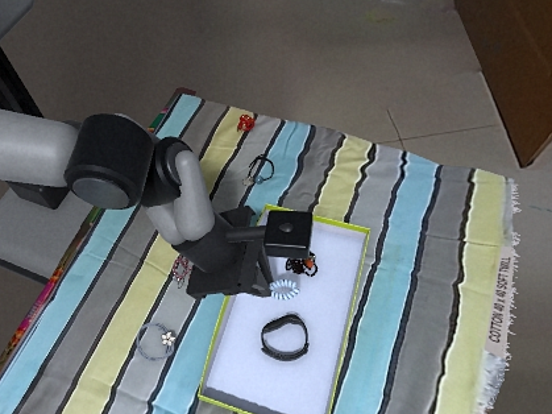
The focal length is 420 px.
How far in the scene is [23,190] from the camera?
0.985 meters

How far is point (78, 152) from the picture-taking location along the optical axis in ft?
1.031

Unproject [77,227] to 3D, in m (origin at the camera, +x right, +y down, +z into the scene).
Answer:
(-0.507, 0.054, 0.994)

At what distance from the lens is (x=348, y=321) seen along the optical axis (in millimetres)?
526

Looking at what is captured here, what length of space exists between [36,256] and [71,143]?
0.775m

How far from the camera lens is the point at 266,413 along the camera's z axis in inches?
18.91

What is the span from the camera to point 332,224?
0.612 metres

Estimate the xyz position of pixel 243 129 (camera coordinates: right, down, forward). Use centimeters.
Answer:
(-6.3, -12.6, 73.2)

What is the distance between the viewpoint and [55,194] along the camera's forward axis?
1.006 meters

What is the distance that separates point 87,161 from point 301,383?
365 mm

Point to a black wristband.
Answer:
[272,326]

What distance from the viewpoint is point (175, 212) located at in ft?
1.270

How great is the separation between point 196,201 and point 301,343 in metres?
0.259

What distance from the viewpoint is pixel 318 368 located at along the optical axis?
1.687 feet
